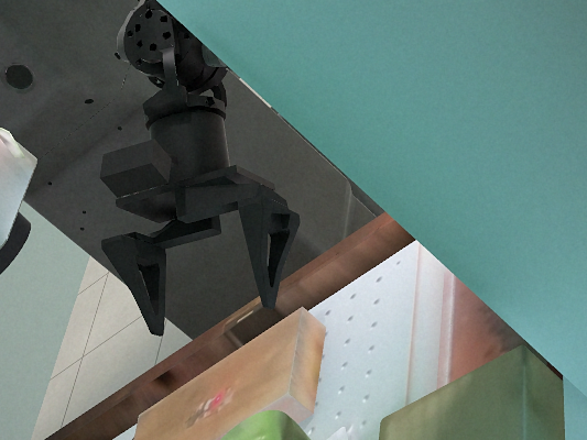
- Report the point-to-point distance between the surface at (113, 11) and the surface at (175, 261). I need it in metres.
- Best guess: 0.26 metres.
- Report the point-to-point distance between the surface at (171, 381) and the surface at (465, 378). I need it in metres.
- Best guess: 0.55 metres.
- Report the point-to-point distance between the surface at (387, 375) and the surface at (397, 276). I need it in metres.
- Best guess: 0.10 metres.
- please estimate depth for the surface at (113, 11)
I need it in metres.
- Roughly 1.55 metres from the viewpoint.
